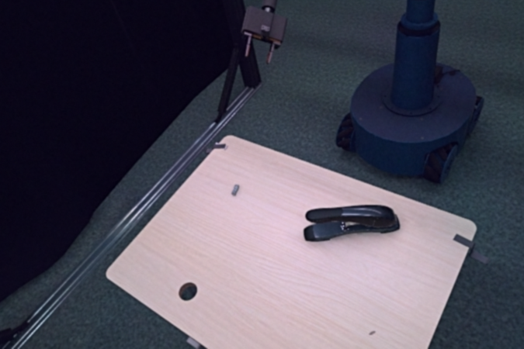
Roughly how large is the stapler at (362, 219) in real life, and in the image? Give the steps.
Actual size ≈ 22.7 cm
Edges: (308, 226), (397, 216)
Apparent size = sqrt((397 - 308)^2 + (226 - 216)^2) = 90 px
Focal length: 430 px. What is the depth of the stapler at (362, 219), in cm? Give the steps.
Depth = focal length * actual size / apparent size = 430 * 22.7 / 90 = 108.5 cm
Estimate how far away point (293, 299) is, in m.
1.034
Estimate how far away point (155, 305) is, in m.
1.100
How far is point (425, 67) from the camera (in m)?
1.742
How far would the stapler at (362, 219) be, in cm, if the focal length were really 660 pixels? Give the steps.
Depth = focal length * actual size / apparent size = 660 * 22.7 / 90 = 166.5 cm
